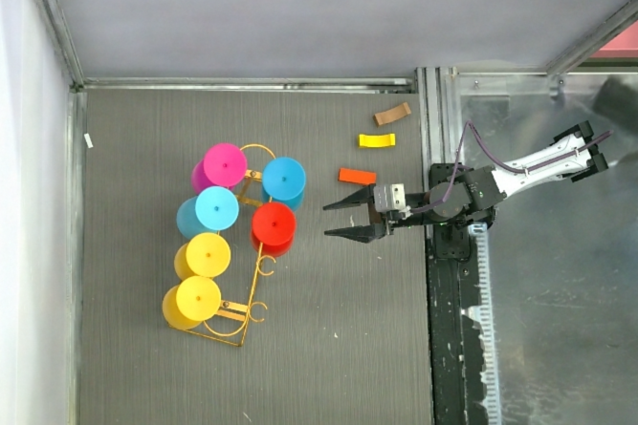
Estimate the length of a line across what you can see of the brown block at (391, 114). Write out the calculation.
True span ~ 7.9 cm
Endpoints: (374, 121), (409, 108)
Span in pixels = sqrt((409 - 374)**2 + (121 - 108)**2) = 37 px
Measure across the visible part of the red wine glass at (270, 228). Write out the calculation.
True span ~ 7.2 cm
Endpoints: (251, 225), (293, 233)
Span in pixels = sqrt((293 - 251)**2 + (233 - 225)**2) = 43 px
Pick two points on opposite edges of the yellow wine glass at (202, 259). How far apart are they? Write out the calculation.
True span ~ 7.2 cm
Endpoints: (189, 241), (215, 276)
Span in pixels = sqrt((215 - 189)**2 + (276 - 241)**2) = 44 px
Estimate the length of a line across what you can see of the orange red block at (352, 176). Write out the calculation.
True span ~ 7.7 cm
Endpoints: (338, 174), (374, 180)
Span in pixels = sqrt((374 - 338)**2 + (180 - 174)**2) = 36 px
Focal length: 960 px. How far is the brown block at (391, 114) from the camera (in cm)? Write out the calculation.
Depth = focal length * true span / span in pixels = 960 * 7.9 / 37 = 205.0 cm
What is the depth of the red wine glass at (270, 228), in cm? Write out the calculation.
Depth = focal length * true span / span in pixels = 960 * 7.2 / 43 = 160.7 cm
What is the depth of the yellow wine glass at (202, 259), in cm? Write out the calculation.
Depth = focal length * true span / span in pixels = 960 * 7.2 / 44 = 157.1 cm
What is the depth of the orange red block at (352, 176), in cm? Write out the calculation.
Depth = focal length * true span / span in pixels = 960 * 7.7 / 36 = 205.3 cm
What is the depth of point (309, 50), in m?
1.93
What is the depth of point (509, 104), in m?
2.07
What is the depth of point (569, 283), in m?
2.02
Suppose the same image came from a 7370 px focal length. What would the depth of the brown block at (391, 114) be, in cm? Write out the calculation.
Depth = focal length * true span / span in pixels = 7370 * 7.9 / 37 = 1573.6 cm
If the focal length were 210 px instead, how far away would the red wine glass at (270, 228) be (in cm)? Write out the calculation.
Depth = focal length * true span / span in pixels = 210 * 7.2 / 43 = 35.2 cm
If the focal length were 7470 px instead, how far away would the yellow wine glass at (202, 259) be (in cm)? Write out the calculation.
Depth = focal length * true span / span in pixels = 7470 * 7.2 / 44 = 1222.4 cm
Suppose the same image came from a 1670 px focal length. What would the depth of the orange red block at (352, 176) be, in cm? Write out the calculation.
Depth = focal length * true span / span in pixels = 1670 * 7.7 / 36 = 357.2 cm
